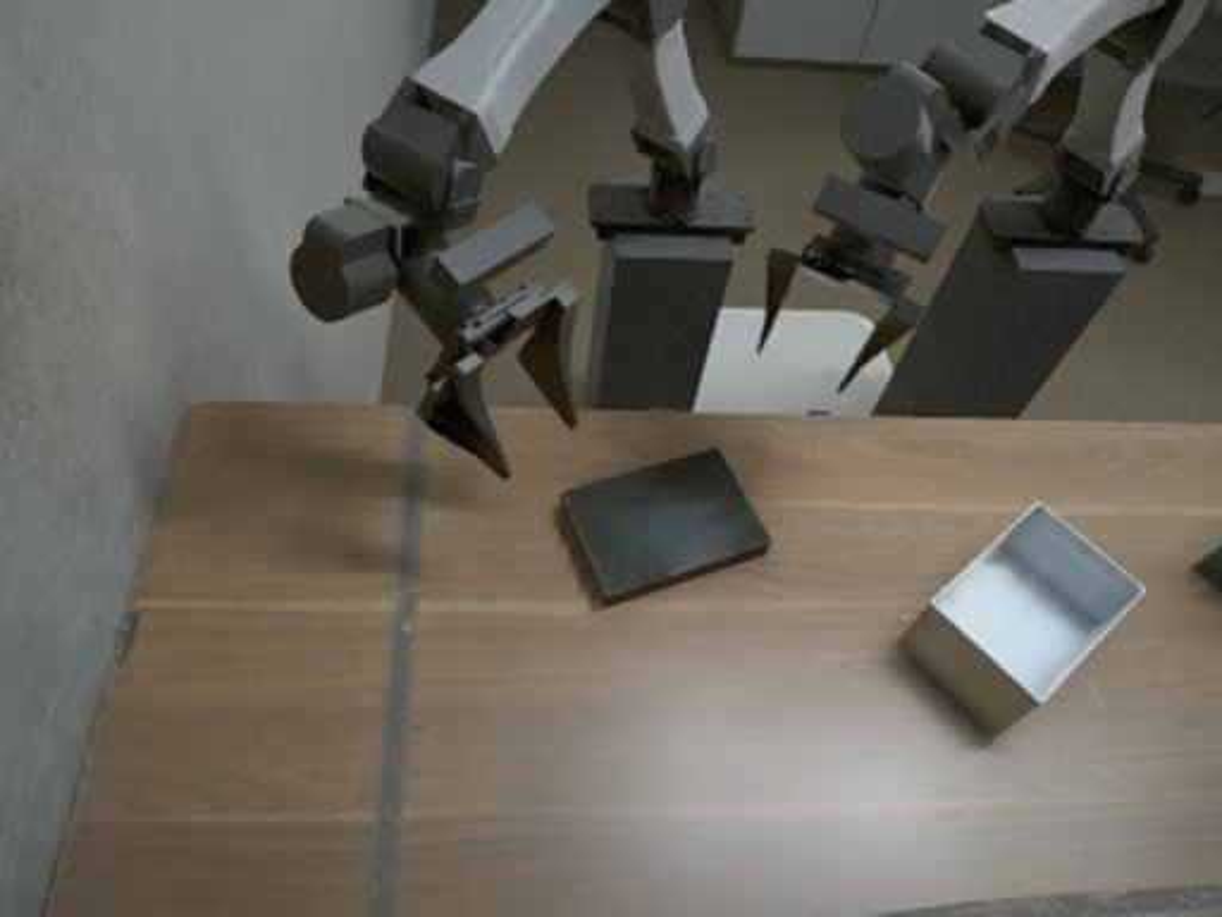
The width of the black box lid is 11.6 cm.
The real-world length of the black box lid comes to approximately 16.6 cm.
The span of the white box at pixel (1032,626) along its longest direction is 18.0 cm.
